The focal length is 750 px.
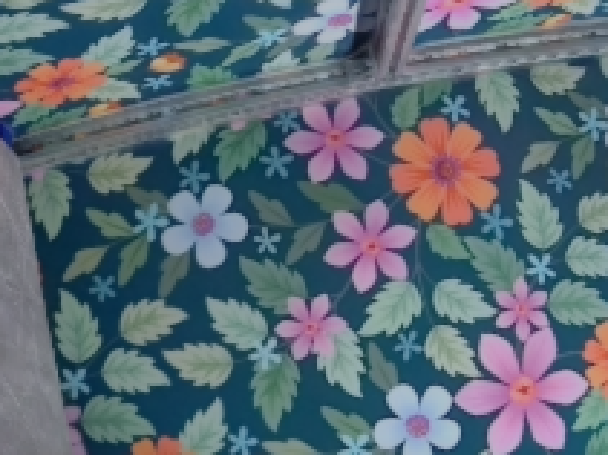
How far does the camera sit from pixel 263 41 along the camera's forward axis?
716mm

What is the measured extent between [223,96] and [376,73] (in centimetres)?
16.1

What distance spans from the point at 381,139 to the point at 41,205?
373mm

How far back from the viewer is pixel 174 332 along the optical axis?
0.75 m

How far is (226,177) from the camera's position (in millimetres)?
789

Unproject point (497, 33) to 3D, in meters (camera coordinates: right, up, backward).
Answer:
(0.214, 0.220, -0.804)

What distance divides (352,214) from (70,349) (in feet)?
1.07

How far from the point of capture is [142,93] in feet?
2.47

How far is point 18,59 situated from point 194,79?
196 millimetres

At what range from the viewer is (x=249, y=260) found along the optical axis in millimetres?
769

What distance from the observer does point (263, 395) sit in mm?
742

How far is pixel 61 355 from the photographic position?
2.440 ft

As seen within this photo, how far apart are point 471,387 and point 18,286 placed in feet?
1.49

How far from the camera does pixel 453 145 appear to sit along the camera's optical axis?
2.634ft

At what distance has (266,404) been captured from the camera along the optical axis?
74.0 cm

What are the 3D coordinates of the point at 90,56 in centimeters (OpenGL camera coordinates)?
(-19.0, 15.8, -64.8)

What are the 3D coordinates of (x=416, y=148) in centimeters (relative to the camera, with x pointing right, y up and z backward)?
(12.1, 8.6, -80.1)
